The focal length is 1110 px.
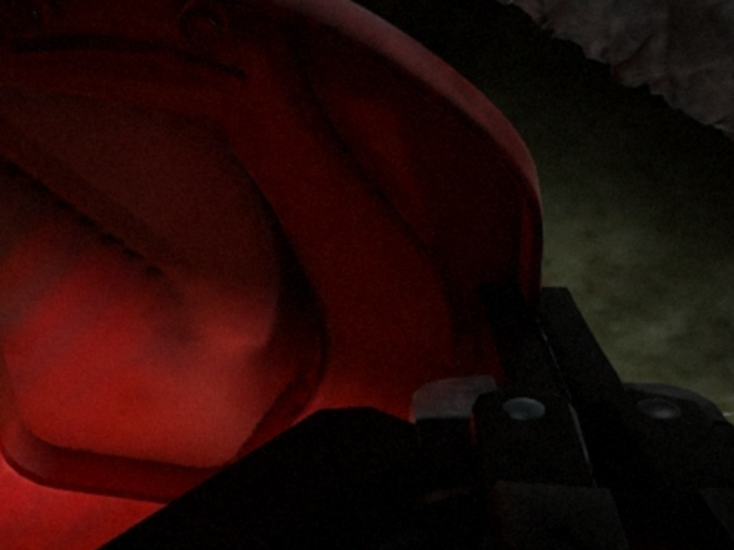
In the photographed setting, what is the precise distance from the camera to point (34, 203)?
0.569 feet

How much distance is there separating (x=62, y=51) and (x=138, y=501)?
3.69 inches

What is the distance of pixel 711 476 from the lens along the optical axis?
0.372ft

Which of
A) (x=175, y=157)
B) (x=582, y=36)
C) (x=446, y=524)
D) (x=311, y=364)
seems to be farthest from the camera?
(x=582, y=36)

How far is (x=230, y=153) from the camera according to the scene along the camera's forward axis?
0.166 meters

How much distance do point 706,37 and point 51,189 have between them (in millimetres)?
138

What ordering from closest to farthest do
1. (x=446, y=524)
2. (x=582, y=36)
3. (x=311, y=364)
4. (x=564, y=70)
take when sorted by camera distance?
(x=446, y=524) < (x=311, y=364) < (x=582, y=36) < (x=564, y=70)

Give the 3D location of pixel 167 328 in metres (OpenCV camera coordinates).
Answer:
(-0.034, 0.009, 0.189)

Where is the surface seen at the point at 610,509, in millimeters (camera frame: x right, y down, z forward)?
(22, 21, 100)

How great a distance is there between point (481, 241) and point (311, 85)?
1.39 inches

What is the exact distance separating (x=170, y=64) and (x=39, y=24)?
0.017 m

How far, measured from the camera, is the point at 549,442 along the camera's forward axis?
11.8cm

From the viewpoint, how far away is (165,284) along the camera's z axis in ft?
0.600

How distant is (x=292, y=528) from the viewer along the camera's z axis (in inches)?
4.11

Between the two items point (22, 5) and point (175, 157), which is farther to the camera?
point (175, 157)

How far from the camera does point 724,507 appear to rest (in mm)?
102

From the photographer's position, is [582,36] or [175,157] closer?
[175,157]

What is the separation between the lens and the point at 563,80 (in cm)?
27.1

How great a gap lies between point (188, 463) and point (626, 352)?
0.511 feet

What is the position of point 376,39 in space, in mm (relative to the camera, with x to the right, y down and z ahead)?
(1, -29, 136)

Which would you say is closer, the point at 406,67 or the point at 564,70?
the point at 406,67

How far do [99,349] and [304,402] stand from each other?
0.122 ft

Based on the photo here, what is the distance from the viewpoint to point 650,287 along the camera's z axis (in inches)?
12.05
